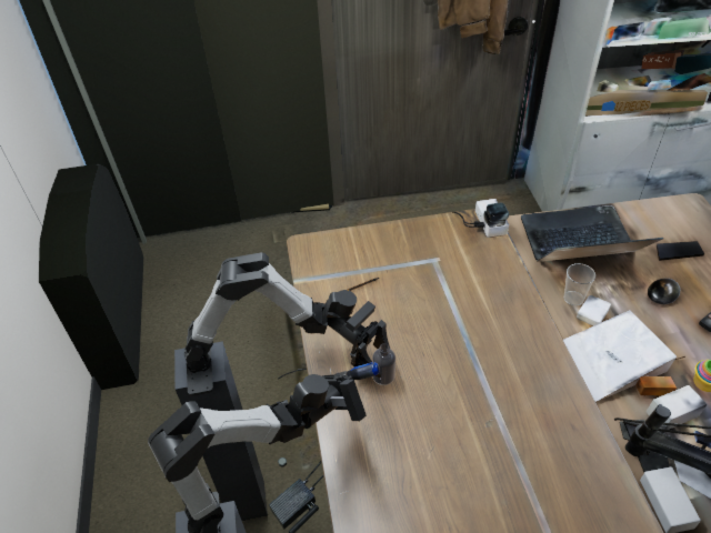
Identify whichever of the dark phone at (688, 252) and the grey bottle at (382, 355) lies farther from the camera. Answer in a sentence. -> The dark phone is farther.
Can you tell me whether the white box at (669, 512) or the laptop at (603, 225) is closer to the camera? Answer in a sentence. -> The white box is closer to the camera.
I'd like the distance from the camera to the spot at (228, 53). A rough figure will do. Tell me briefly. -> Roughly 3.0m from the viewpoint.
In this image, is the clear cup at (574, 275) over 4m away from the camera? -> Nope
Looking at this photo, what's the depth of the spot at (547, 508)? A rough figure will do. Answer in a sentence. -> It's about 1.6m away.
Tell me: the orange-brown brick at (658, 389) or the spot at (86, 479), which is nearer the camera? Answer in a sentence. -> Pretty sure it's the orange-brown brick at (658, 389).
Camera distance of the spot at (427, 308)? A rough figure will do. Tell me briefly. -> Close to 2.0m.
